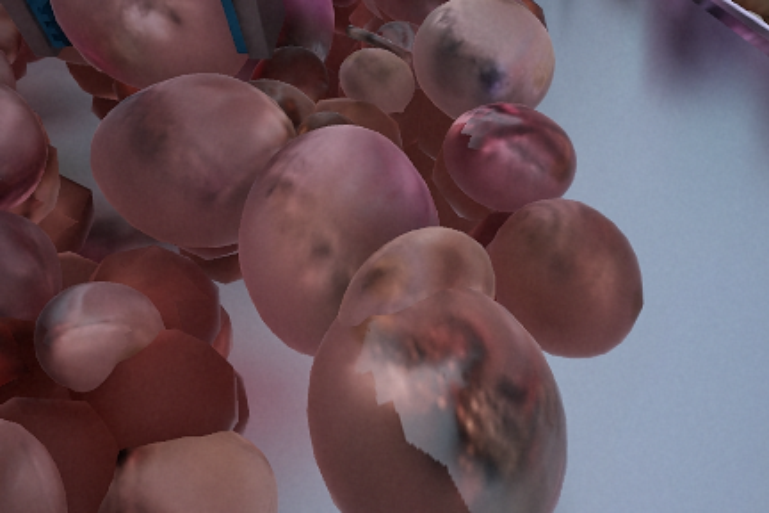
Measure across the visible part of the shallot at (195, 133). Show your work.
True size: about 4.1 cm
Opposite edges: (141, 231), (227, 76)
Size in the image = sqrt((227 - 141)^2 + (231 - 76)^2) = 177 px
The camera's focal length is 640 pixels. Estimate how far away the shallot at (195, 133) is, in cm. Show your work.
Distance from the camera = focal length * true size / size in the image = 640 * 4.1 / 177 = 14.8 cm
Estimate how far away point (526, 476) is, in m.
0.083
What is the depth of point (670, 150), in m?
0.135
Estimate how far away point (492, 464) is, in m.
0.082
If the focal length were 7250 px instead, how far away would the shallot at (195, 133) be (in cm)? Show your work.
Distance from the camera = focal length * true size / size in the image = 7250 * 4.1 / 177 = 167.9 cm
